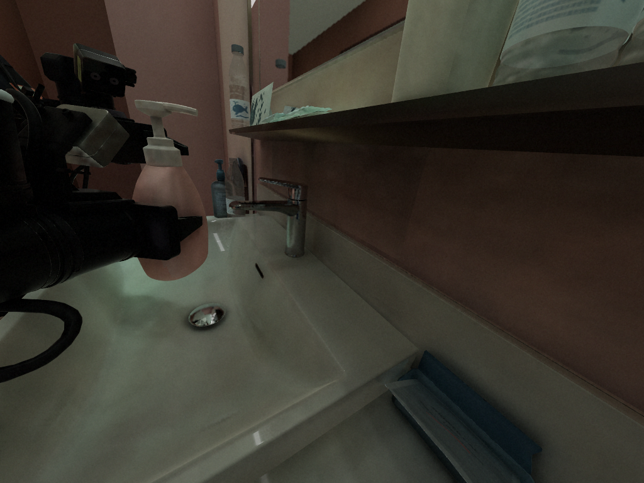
- the blue-grey open box located at 440,378 depth estimate (cm): 24.7
- the chrome faucet located at 294,231 ↔ pixel 405,176 distance (cm): 23.5
- distance between the blue-grey open box located at 440,378 and the clear water bottle located at 235,75 (cm): 86.9
- which farther pixel 438,347 vs the clear water bottle located at 235,75: clear water bottle located at 235,75
- pixel 217,364 camera distance (cm): 33.1
- lens-to-chrome faucet located at 294,231 distance (cm): 43.5
- pixel 414,397 → pixel 217,364 length (cm): 28.4
- sensor-to-pixel 414,397 distance (cm): 21.3
